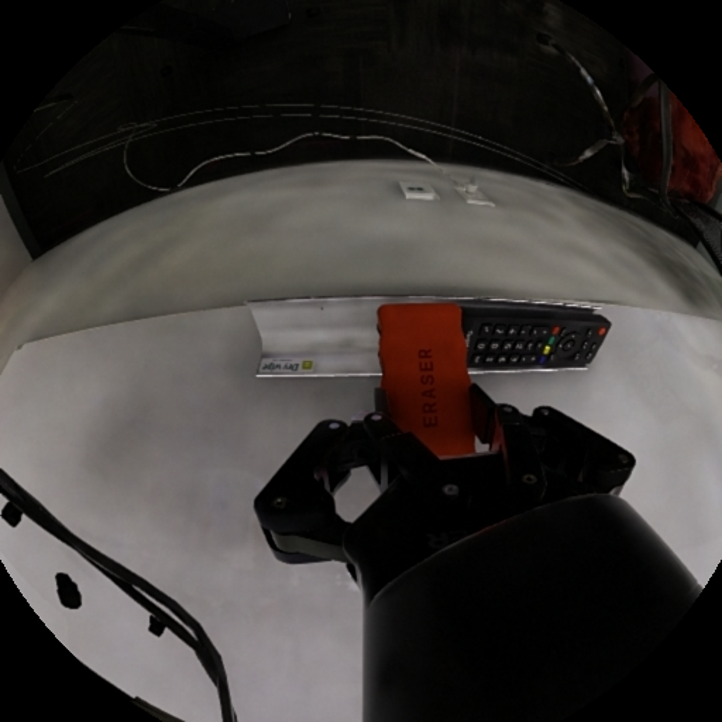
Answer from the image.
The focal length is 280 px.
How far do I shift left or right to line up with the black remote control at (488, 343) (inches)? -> right by 2.3
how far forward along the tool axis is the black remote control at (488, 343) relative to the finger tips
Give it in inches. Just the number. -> 1.5
